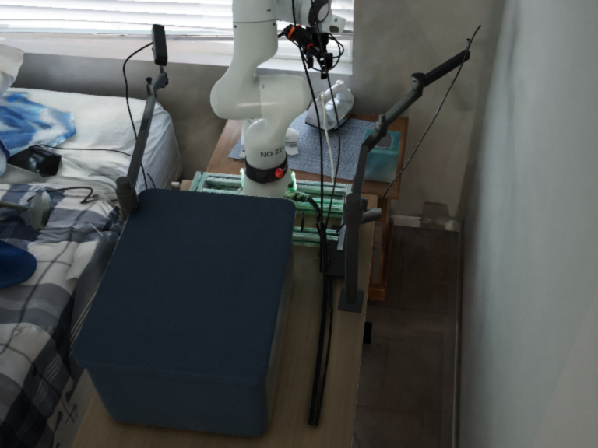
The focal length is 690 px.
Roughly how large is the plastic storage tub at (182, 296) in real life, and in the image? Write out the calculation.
Actual size ≈ 54.9 cm
Opposite edges: (170, 426), (197, 191)
Apparent size = √((197 - 170)² + (426 - 191)²) = 237 px
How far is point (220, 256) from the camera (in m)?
1.524
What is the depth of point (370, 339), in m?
2.419
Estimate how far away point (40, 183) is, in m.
2.263
